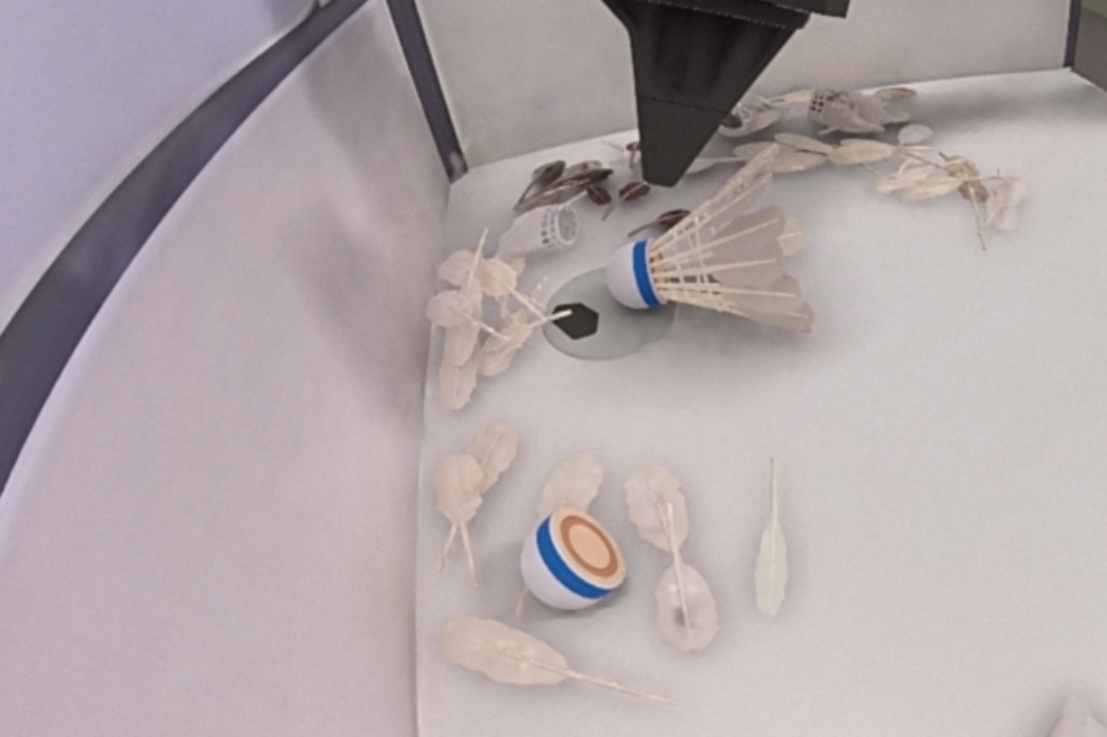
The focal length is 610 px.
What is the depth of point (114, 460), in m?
0.07
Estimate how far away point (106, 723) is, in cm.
4.5
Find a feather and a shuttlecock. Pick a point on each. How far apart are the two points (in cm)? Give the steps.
Feather: at (772, 564), depth ~ 15.6 cm
Shuttlecock: at (763, 236), depth ~ 19.7 cm
Difference in the image plane ~ 9.5 cm
Depth difference = 19.7 - 15.6 = 4.1 cm
Straight-line distance = sqrt(difference in the image plane**2 + depth difference**2) = sqrt(9.5**2 + 4.1**2) = 10.3 cm
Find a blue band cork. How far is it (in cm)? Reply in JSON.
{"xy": [558, 564], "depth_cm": 14.1}
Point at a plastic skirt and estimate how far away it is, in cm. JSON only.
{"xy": [836, 109], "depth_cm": 32.4}
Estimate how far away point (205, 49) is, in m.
0.12
